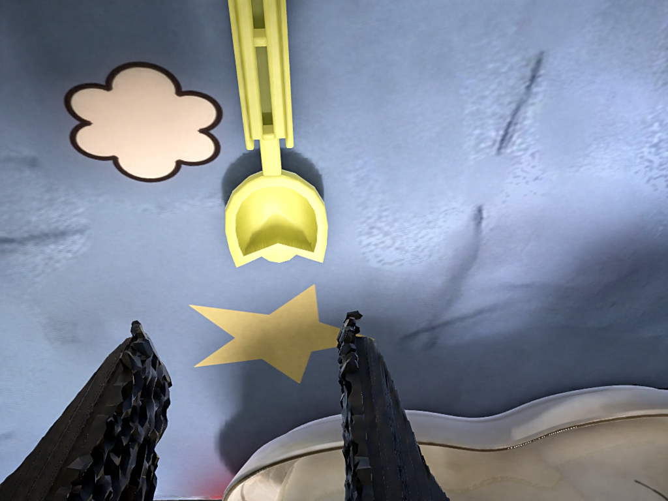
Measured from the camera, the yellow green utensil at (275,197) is 17.8 cm away.
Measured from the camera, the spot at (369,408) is 10.1 cm away.
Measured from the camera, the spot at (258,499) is 30.4 cm away.
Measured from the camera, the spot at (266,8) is 13.3 cm away.
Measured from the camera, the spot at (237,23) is 13.5 cm away.
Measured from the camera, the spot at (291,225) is 18.4 cm away.
